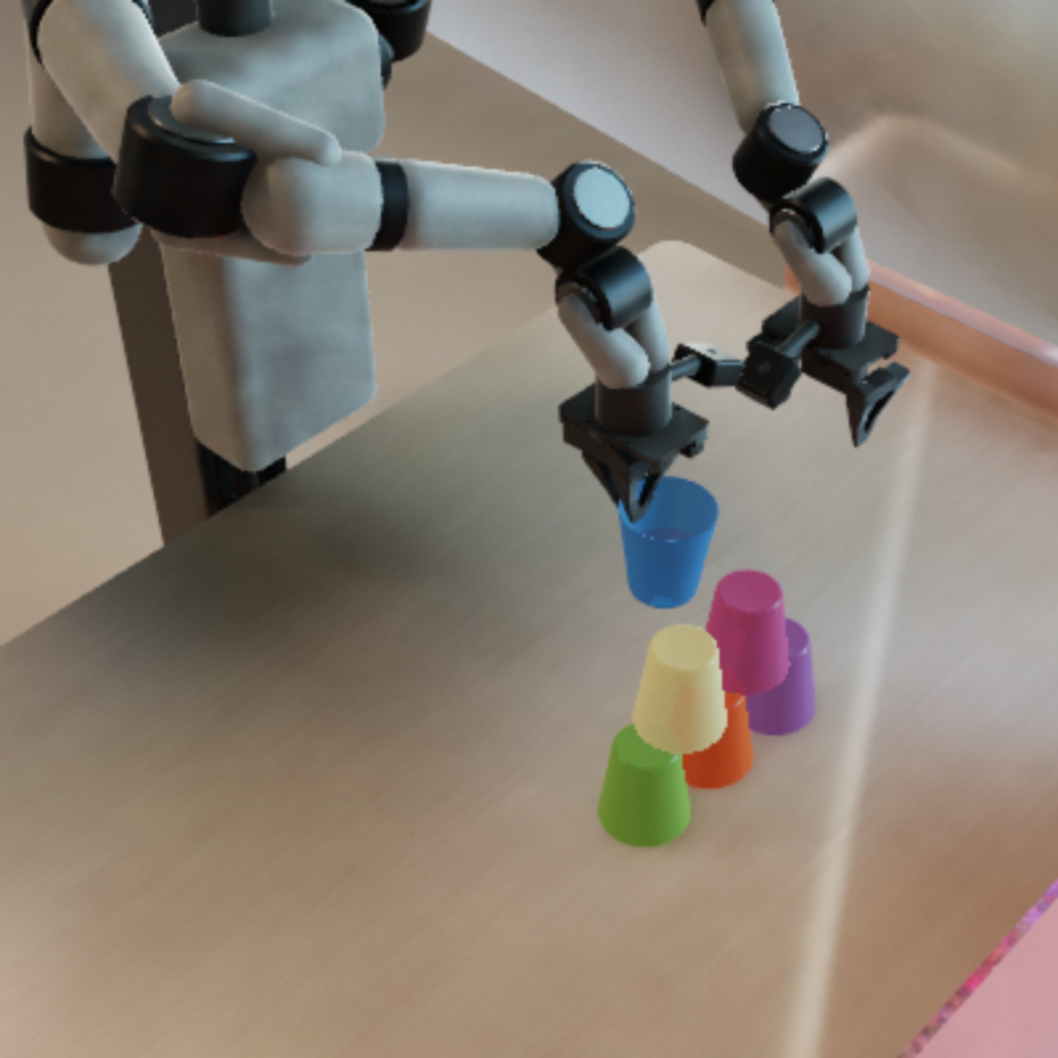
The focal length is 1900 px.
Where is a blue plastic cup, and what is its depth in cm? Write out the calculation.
Pixel: (665, 583)
Endpoints: (669, 476), (669, 607)
Size in the image = 607 - 476 = 131 px
Physical size: about 10.4 cm
Depth = focal length * physical size / size in the image = 1900 * 10.4 / 131 = 150.8 cm
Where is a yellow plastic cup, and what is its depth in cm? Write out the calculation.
Pixel: (662, 710)
Endpoints: (679, 624), (679, 753)
Size in the image = 753 - 624 = 129 px
Physical size: about 10.6 cm
Depth = focal length * physical size / size in the image = 1900 * 10.6 / 129 = 156.1 cm
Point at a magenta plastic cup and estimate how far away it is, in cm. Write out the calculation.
Pixel: (752, 641)
Endpoints: (740, 568), (753, 695)
Size in the image = sqrt((753 - 740)^2 + (695 - 568)^2) = 128 px
Physical size: about 10.7 cm
Depth = focal length * physical size / size in the image = 1900 * 10.7 / 128 = 158.8 cm
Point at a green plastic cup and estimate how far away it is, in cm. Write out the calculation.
Pixel: (657, 781)
Endpoints: (603, 785), (684, 785)
Size in the image = 684 - 603 = 81 px
Physical size: about 6.7 cm
Depth = focal length * physical size / size in the image = 1900 * 6.7 / 81 = 157.2 cm
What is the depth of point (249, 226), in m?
1.24
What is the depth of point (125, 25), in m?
1.30
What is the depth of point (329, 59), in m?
1.52
